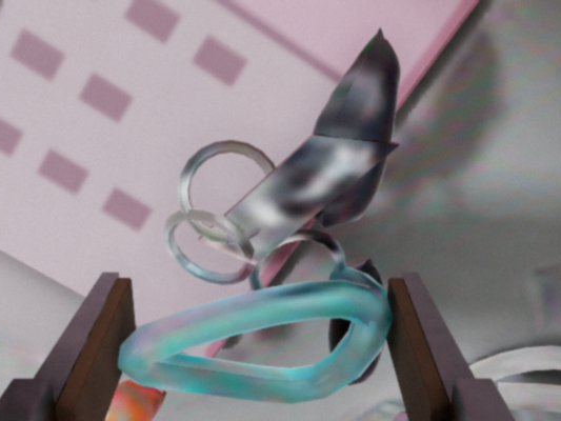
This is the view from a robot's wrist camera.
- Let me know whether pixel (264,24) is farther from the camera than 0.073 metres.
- yes
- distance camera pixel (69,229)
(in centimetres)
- approximately 20.2 centimetres
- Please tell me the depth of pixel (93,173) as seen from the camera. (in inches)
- approximately 7.7 inches
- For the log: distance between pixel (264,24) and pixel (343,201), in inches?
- approximately 2.4 inches
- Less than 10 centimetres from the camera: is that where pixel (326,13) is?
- no
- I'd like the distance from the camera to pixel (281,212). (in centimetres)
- approximately 14.4 centimetres
